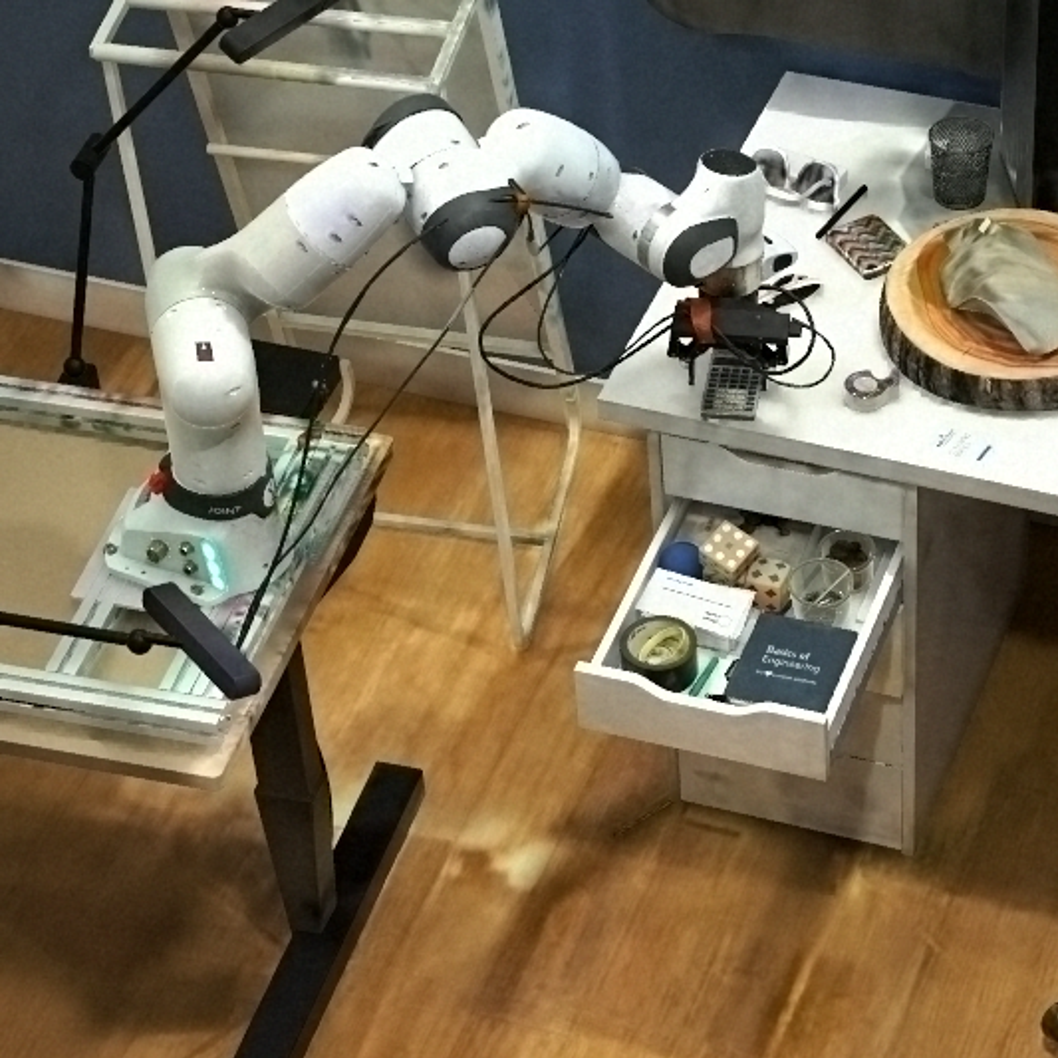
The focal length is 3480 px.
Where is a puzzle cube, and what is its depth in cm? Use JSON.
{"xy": [727, 540], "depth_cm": 443.6}
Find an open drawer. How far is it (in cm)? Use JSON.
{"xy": [616, 713], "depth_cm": 430.7}
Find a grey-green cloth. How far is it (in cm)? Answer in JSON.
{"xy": [1031, 290], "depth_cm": 433.5}
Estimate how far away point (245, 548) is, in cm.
407.1
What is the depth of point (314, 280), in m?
3.836
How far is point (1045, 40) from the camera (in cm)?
436.5
